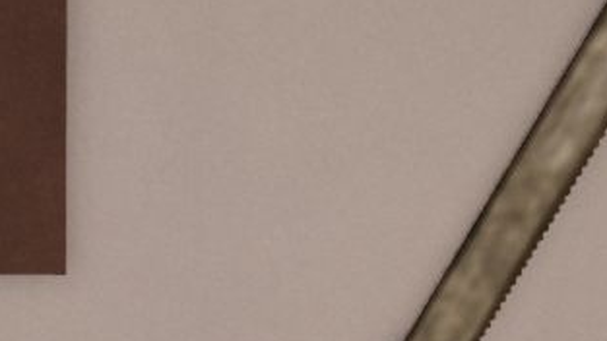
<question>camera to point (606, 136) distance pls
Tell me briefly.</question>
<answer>I'd say 273 mm.</answer>
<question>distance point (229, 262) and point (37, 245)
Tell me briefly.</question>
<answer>About 54 mm apart.</answer>
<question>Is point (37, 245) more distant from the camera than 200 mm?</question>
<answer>Yes.</answer>
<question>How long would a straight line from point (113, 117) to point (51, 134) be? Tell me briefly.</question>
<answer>Best guess: 17 mm.</answer>
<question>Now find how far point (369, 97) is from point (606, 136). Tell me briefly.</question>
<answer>~69 mm</answer>
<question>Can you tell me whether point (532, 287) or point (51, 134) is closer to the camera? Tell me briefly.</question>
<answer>Pretty sure it's point (51, 134).</answer>
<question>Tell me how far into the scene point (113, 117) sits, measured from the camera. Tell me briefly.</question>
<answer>Depth: 241 mm.</answer>
